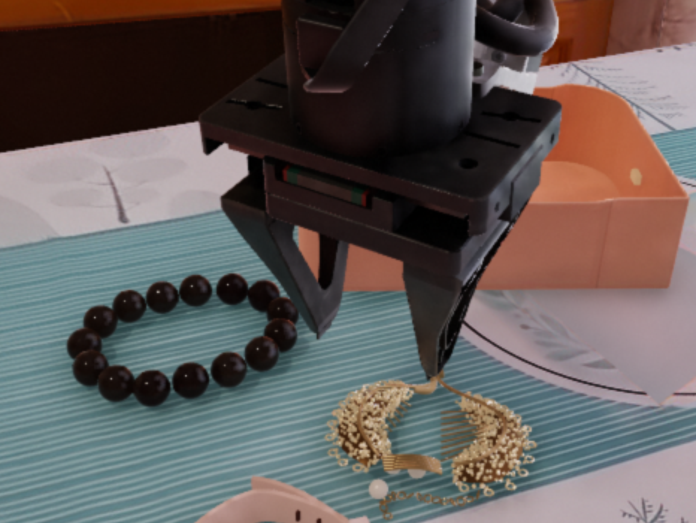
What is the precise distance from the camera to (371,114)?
282 mm

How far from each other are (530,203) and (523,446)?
0.13m

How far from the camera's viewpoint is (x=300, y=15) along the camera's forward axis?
0.900ft

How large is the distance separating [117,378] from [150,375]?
0.045 ft

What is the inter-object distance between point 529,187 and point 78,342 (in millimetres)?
220

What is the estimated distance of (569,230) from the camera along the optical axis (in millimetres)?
468

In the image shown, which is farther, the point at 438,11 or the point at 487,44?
the point at 487,44

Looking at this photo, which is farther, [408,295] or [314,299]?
[314,299]

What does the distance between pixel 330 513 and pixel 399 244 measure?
0.358 ft

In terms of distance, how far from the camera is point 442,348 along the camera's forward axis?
352mm

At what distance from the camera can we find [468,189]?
276 mm

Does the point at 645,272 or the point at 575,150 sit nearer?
the point at 645,272

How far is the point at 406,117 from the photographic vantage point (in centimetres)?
28.3

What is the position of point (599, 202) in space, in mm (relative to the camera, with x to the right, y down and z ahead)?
(117, -27, 460)

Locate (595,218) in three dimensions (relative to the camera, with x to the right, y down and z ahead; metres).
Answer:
(0.116, -0.020, 0.465)

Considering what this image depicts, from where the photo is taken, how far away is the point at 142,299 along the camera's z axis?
45.7cm

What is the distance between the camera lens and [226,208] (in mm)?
328

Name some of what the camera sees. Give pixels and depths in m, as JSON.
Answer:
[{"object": "gold hair comb clip", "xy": [510, 437], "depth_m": 0.382}, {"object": "black bead bracelet", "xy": [88, 363], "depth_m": 0.415}]
